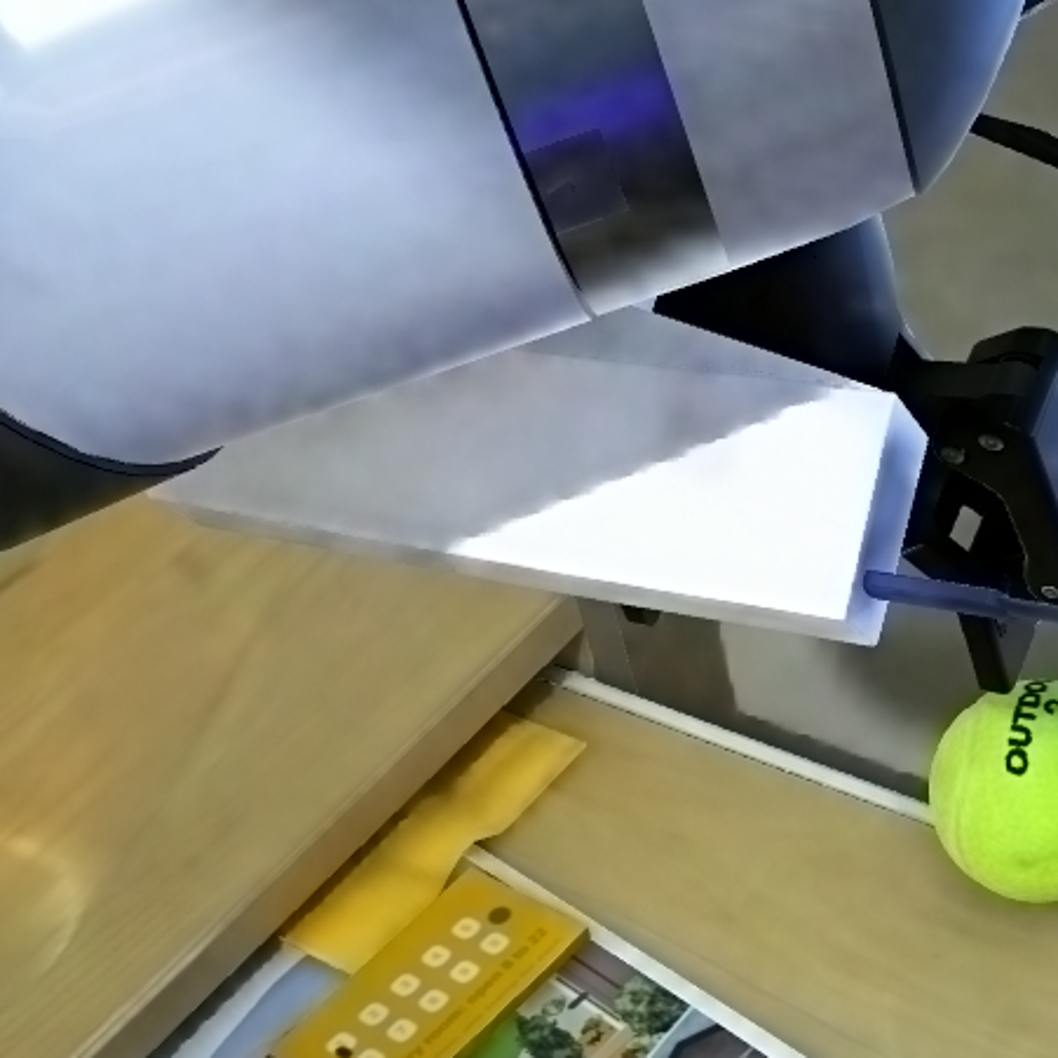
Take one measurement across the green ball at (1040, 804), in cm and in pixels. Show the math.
Physical span ≈ 6.6 cm
Endpoints: (1040, 680), (1040, 903)
Span in pixels = 903 - 680 = 223 px
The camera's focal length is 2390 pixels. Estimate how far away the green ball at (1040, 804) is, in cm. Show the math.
Distance = focal length × physical span / span in pixels = 2390 × 6.6 / 223 = 70.7 cm
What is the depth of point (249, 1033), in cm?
73.1
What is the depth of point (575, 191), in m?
0.282
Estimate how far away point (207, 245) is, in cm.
27.5
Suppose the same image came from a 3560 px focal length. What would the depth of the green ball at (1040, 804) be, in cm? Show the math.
Distance = focal length × physical span / span in pixels = 3560 × 6.6 / 223 = 105.4 cm
